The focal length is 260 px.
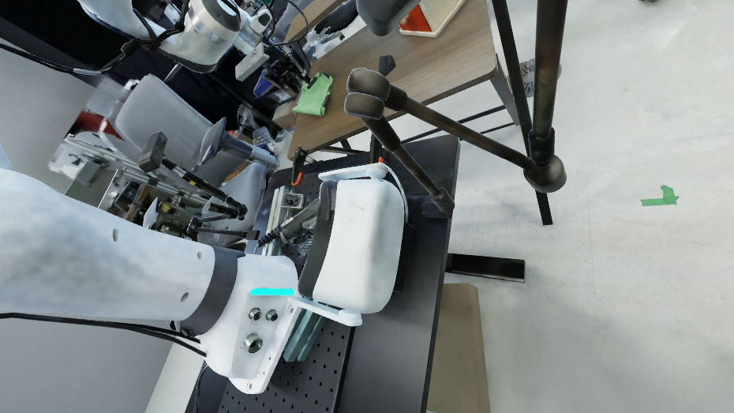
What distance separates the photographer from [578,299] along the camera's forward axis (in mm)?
823

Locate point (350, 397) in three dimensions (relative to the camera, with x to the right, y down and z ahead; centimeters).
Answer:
(-2.4, 28.9, 39.4)

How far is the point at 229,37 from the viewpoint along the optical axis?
0.60 m

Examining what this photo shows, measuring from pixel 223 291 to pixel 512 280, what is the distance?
3.027ft

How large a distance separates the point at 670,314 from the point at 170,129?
2.06 meters

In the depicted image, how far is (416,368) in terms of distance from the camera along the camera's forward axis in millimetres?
354

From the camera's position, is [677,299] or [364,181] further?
[677,299]

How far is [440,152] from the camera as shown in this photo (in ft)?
1.53

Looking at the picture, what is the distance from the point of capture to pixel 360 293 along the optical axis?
0.29 meters

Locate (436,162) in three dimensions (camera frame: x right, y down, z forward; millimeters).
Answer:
(125, -80, 464)

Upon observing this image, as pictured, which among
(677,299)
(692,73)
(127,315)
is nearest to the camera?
(127,315)

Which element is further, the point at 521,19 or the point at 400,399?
the point at 521,19

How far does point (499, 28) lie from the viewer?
694 mm

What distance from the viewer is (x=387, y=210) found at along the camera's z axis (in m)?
0.33

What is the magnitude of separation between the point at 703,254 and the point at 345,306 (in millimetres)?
1024

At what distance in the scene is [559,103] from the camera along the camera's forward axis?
3.529 feet

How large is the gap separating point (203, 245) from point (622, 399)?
1089 mm
